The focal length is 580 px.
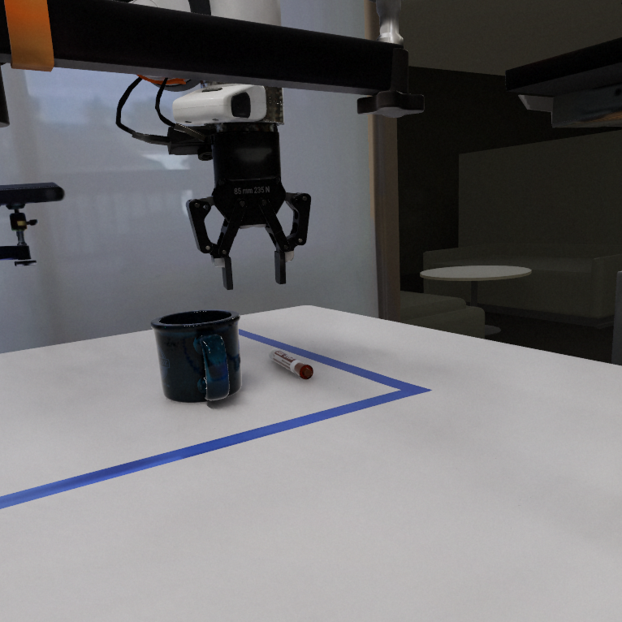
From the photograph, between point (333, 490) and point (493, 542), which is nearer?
point (493, 542)

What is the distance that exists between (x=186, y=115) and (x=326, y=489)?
37.8 cm

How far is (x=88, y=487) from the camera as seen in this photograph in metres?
0.452

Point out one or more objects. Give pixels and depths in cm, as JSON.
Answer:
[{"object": "dark mug", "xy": [198, 373], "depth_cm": 64.0}]

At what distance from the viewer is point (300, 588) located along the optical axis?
1.030 ft

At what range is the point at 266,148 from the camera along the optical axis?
62.3 centimetres

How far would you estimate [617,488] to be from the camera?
1.340ft

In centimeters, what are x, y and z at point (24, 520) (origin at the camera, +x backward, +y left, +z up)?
(-40.5, 20.8, -15.2)

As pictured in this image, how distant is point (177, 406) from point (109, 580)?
0.319m

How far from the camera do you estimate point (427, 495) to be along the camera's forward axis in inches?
16.20

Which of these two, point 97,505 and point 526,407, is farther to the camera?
point 526,407

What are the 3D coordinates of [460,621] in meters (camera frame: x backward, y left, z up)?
(-0.282, -0.075, -0.157)

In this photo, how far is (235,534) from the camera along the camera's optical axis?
372 mm

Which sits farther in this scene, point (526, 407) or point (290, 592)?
point (526, 407)

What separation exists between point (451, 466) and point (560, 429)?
130 millimetres

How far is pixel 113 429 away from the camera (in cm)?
57.9

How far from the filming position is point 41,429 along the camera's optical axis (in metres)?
0.590

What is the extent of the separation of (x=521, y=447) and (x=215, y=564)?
0.282m
